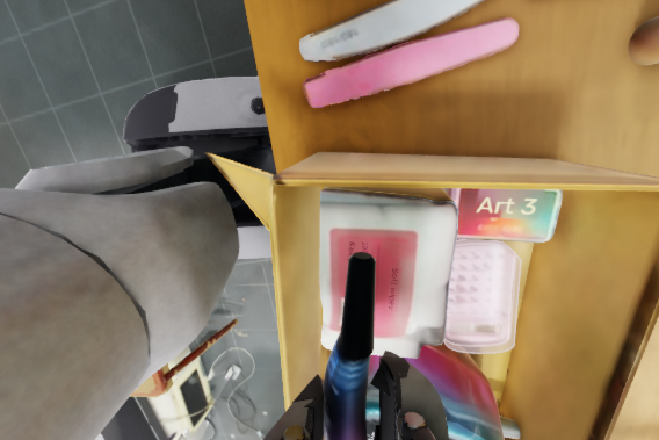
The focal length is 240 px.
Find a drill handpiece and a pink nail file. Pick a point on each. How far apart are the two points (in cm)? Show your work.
Drill handpiece: pixel (349, 375), depth ≈ 11.6 cm
Pink nail file: pixel (359, 74), depth ≈ 21.4 cm
Difference across the image ≈ 18.7 cm
Depth difference = 21.4 - 11.6 = 9.8 cm
Distance = sqrt(difference across the image^2 + depth difference^2) = sqrt(18.7^2 + 9.8^2) = 21.1 cm
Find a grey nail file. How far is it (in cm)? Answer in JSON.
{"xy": [398, 21], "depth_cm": 20.0}
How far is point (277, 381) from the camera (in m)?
1.480
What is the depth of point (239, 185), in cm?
13.9
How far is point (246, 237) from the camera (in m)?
0.814
